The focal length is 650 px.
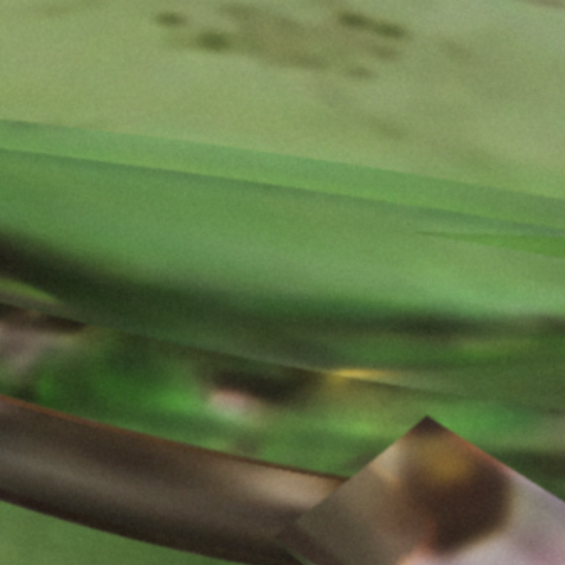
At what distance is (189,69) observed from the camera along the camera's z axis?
0.268 ft

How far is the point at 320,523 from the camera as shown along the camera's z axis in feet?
0.24

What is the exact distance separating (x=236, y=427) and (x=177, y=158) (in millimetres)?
98

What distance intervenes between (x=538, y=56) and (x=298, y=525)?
7.5cm

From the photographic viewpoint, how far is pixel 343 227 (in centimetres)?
7.9

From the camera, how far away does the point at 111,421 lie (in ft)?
0.51

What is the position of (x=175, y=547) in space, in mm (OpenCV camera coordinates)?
(-13, 33, 75)

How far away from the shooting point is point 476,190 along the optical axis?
0.07 metres

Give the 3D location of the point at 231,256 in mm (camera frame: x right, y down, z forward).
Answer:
(-7, -4, 91)

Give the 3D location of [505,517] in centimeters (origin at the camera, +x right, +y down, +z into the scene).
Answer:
(2.8, 3.0, 7.5)

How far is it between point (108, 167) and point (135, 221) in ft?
0.04

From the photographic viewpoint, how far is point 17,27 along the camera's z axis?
0.08 meters

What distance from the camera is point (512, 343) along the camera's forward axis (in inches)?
4.43

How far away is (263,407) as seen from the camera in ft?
0.52

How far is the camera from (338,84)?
83 millimetres
